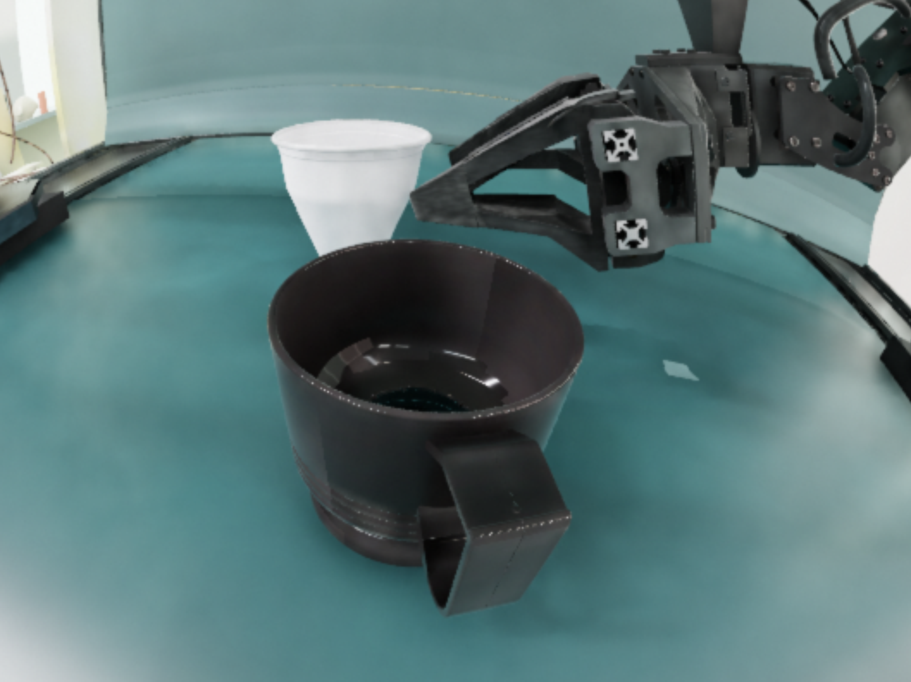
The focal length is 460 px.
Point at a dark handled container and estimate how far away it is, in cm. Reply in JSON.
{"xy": [486, 348], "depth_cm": 14.9}
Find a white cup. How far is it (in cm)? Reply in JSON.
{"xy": [352, 183], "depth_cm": 19.0}
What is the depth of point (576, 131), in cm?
12.2
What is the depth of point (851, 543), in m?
0.128
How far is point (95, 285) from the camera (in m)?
0.238
